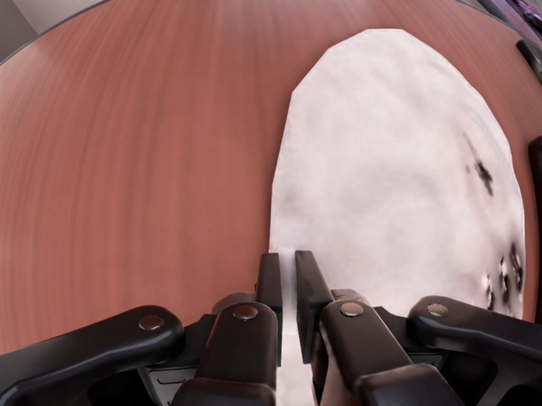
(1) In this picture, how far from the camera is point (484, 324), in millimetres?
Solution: It's about 31 mm away.
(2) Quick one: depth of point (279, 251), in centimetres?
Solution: That's 9.1 cm.
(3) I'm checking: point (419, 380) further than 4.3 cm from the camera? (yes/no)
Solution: No.
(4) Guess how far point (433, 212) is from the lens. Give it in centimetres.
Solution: The camera is 11.7 cm from point (433, 212).
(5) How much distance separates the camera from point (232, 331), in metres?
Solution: It's about 0.040 m away.
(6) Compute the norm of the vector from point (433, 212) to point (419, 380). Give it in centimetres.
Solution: About 12.1 cm apart.
